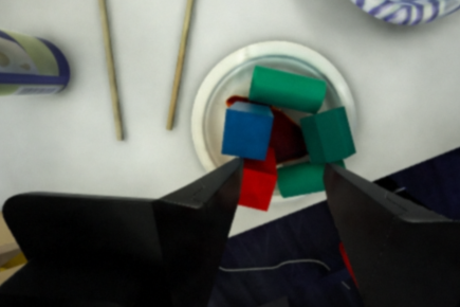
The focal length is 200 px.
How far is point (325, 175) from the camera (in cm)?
10.5
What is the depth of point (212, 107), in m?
0.186
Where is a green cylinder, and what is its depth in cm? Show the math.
Pixel: (301, 91)
Edges: (251, 82), (323, 98)
Size in pixels = √((323 - 251)² + (98 - 82)²) = 74 px
Physical size ≈ 5.9 cm
Distance = focal length · physical size / size in pixels = 200 · 5.9 / 74 = 15.9 cm
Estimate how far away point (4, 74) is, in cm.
14.1
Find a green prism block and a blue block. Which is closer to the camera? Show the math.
Green prism block: pixel (335, 131), depth ≈ 15.7 cm
Blue block: pixel (247, 129), depth ≈ 12.7 cm
Compare the depths: 12.7 < 15.7
Closer to the camera: blue block
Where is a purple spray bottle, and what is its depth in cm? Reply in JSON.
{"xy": [5, 60], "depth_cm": 14.0}
